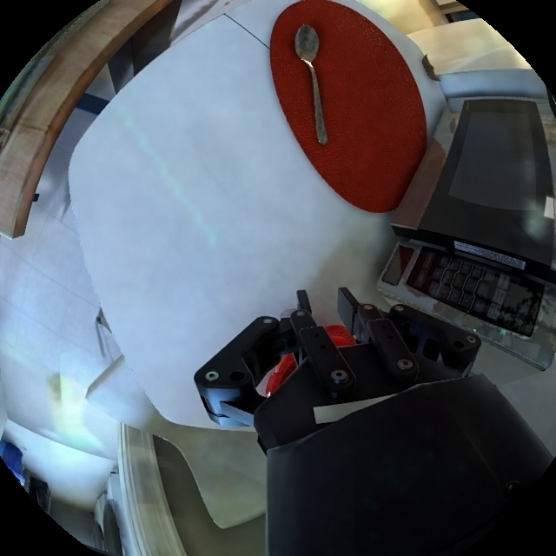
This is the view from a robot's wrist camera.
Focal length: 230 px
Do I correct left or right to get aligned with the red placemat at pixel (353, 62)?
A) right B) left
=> A)
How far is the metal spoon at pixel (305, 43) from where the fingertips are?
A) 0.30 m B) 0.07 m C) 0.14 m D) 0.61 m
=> A)
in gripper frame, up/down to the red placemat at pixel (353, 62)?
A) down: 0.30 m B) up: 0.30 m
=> B)
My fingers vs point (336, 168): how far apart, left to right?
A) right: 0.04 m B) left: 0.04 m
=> A)
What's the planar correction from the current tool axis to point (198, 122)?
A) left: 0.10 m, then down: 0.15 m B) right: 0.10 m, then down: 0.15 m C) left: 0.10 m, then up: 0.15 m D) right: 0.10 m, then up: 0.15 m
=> C)
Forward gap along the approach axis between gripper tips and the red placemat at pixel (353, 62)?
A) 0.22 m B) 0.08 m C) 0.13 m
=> C)
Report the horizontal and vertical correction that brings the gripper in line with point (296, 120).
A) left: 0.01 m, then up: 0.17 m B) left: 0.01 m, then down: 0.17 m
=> A)
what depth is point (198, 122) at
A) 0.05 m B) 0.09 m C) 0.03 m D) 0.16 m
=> D)
